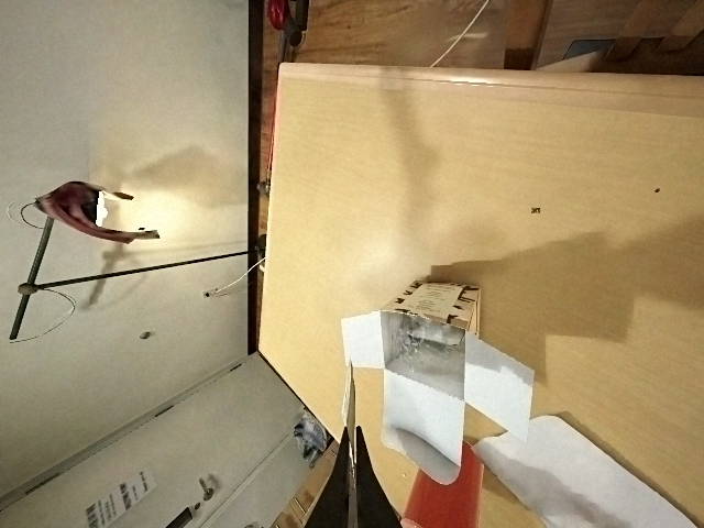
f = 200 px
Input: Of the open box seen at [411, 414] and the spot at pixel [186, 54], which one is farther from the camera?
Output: The spot at pixel [186, 54].
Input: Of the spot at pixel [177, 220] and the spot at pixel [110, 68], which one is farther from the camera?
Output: The spot at pixel [177, 220].
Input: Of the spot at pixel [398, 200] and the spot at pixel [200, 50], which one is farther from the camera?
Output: The spot at pixel [200, 50].
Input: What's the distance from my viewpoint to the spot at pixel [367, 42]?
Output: ~97.5cm.
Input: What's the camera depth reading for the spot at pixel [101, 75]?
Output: ~96.1cm.
